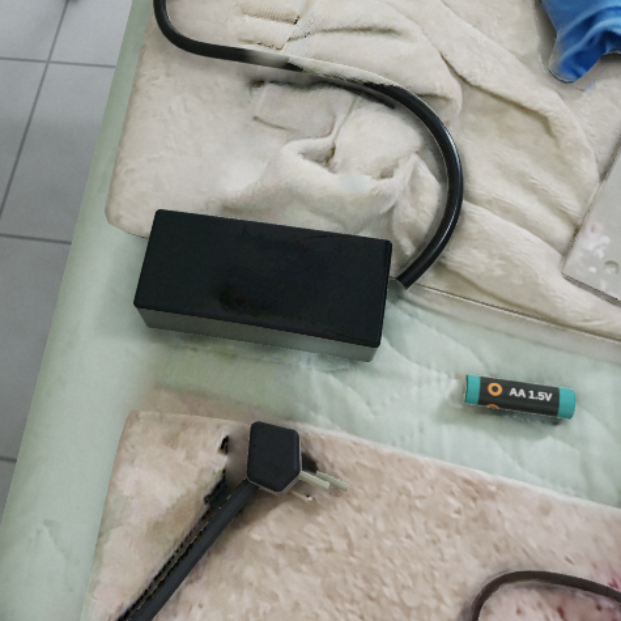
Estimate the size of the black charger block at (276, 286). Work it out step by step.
True size ≈ 12.0 cm
Edges: (141, 267), (385, 302)
Size in pixels = sqrt((385 - 141)^2 + (302 - 267)^2) = 246 px
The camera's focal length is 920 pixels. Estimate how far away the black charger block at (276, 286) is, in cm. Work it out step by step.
Depth = focal length * true size / size in pixels = 920 * 12.0 / 246 = 44.9 cm
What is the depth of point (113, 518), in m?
0.43
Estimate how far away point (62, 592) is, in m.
0.42
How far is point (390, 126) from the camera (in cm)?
49.3
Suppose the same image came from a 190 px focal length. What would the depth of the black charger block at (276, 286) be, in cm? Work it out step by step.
Depth = focal length * true size / size in pixels = 190 * 12.0 / 246 = 9.3 cm
